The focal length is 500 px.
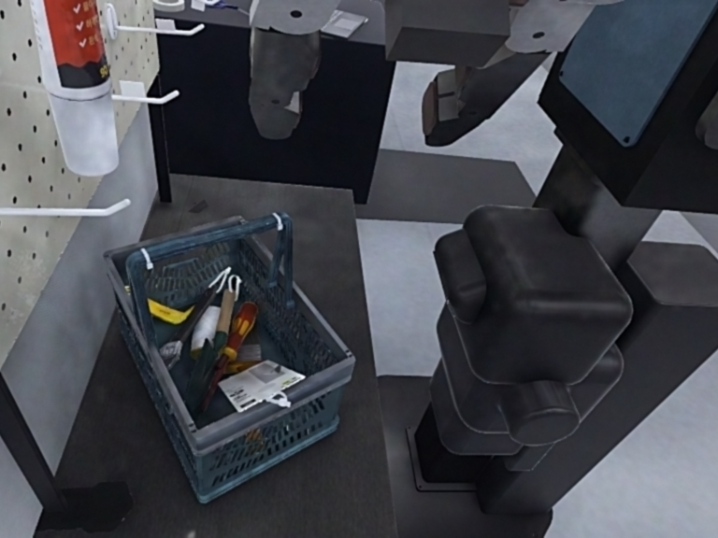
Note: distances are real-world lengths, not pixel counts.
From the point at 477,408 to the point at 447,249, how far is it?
265 millimetres

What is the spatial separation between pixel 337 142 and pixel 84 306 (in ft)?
5.244

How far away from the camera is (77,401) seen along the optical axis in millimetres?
614

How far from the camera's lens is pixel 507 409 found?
28.80 inches

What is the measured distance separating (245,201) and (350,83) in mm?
1105

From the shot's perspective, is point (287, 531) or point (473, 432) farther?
point (473, 432)

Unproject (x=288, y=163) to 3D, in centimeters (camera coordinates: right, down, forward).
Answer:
(-30.8, -45.4, 212.7)

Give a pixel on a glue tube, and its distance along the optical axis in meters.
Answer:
(66, 67), 0.241 meters

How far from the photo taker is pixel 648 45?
1.868 ft

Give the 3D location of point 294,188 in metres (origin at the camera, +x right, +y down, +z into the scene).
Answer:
(-0.140, -0.175, 1.067)

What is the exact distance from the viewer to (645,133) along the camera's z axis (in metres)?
0.571

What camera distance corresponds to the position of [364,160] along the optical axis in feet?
7.061

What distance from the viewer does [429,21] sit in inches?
6.86

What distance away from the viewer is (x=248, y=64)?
6.013ft

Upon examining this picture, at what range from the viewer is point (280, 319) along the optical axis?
27.27 inches

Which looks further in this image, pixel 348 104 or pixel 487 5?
pixel 348 104

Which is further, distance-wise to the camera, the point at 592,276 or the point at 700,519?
the point at 700,519

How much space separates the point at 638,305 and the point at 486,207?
27.2 cm
